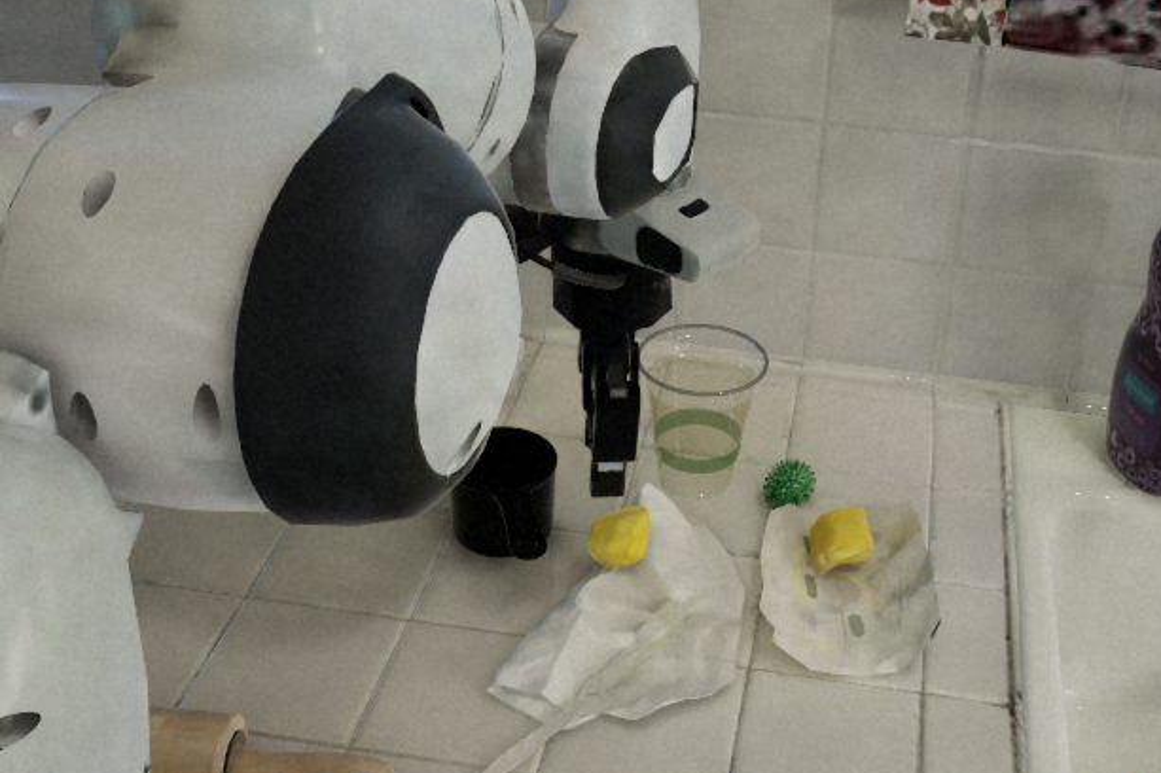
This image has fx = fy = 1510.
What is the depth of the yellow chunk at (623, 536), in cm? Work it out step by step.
Actual size ~ 4.3 cm
Opposite edges: (587, 544), (649, 532)
Size in the image = sqrt((649 - 587)**2 + (544 - 532)**2) = 63 px
Depth = focal length * actual size / size in the image = 1510 * 4.3 / 63 = 103.1 cm
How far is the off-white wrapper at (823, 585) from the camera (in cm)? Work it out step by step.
Actual size ~ 11.3 cm
Opposite edges: (763, 585), (935, 585)
Size in the image = 935 - 763 = 172 px
Depth = focal length * actual size / size in the image = 1510 * 11.3 / 172 = 99.2 cm
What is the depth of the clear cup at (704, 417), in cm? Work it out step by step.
Actual size ~ 13.0 cm
Opposite edges: (704, 323), (704, 501)
Size in the image = 501 - 323 = 178 px
Depth = focal length * actual size / size in the image = 1510 * 13.0 / 178 = 110.3 cm
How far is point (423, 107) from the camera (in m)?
0.42
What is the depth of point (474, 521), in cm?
102.4
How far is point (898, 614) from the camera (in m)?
0.99
